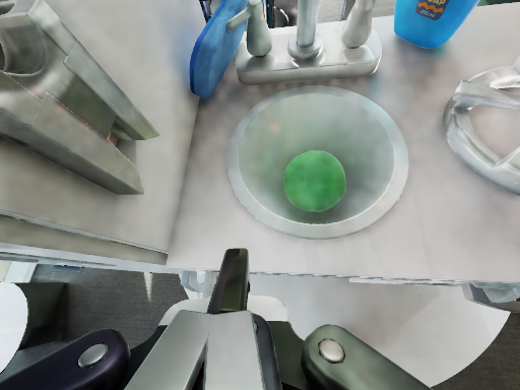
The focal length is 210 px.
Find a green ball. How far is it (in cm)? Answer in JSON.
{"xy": [322, 182], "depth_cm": 19.7}
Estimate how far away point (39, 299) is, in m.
1.230
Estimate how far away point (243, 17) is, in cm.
19.8
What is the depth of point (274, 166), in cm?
26.3
